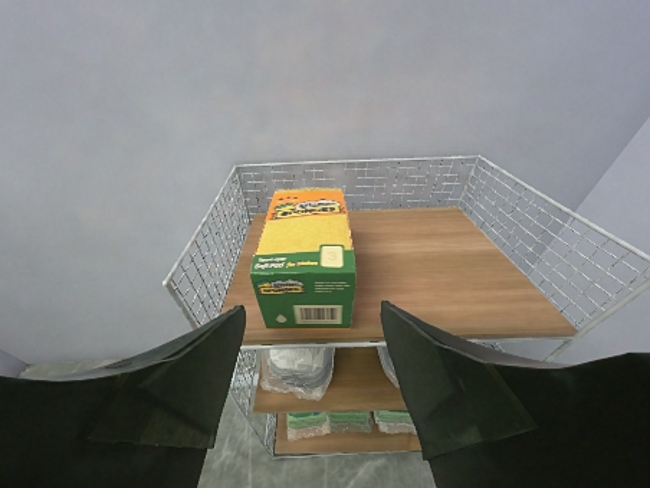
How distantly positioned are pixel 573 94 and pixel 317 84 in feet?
0.977

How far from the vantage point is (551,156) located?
334 millimetres

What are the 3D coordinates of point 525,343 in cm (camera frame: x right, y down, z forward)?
(40.8, 20.3, 50.9)

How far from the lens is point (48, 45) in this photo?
203mm

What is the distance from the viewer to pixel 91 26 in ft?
0.654

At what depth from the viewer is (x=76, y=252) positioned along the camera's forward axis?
355 mm

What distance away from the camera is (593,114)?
0.997ft

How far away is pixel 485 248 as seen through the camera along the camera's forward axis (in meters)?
0.268

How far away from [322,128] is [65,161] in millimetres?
324

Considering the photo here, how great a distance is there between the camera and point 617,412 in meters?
0.036

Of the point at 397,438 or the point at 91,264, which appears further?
the point at 397,438

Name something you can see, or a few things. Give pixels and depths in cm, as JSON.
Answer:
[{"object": "shelf", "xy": [456, 282], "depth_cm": 23.0}, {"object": "cleaning sponge pack", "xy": [294, 287], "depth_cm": 15.6}]

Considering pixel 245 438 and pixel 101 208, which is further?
pixel 245 438

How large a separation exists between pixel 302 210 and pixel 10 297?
2.047ft

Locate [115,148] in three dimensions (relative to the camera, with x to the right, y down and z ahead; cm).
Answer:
(-25.8, -11.7, 26.6)

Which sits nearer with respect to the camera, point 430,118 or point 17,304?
point 430,118

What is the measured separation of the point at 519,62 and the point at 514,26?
0.036 meters

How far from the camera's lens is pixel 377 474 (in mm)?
427
